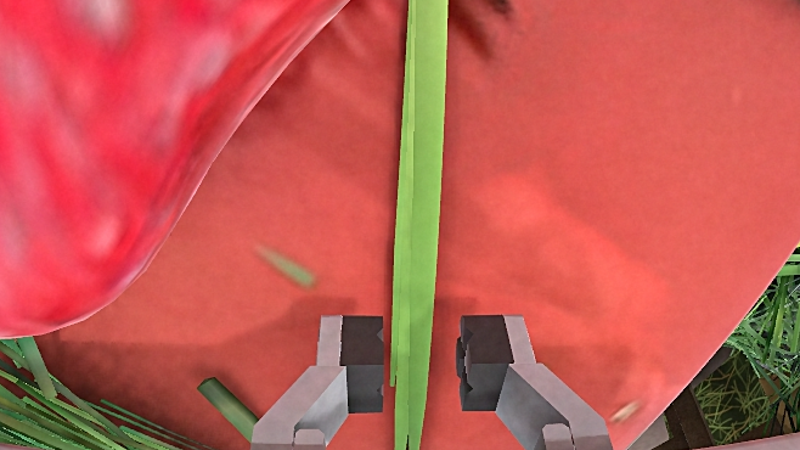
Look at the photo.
how far ahead along the gripper direction is the long green leaf at 422,123
A rough figure will do.
1 cm
Give me the fingertip distance to the spot at 551,73.
a: 1 cm
b: 4 cm
c: 7 cm
d: 2 cm
c
How much reach is still needed along the approach axis to get level with the spot at 431,296? A rough figure will do.
1 cm
Is the gap between the fingertips and the spot at 658,18 smaller than 5 cm?
a: No
b: Yes
a
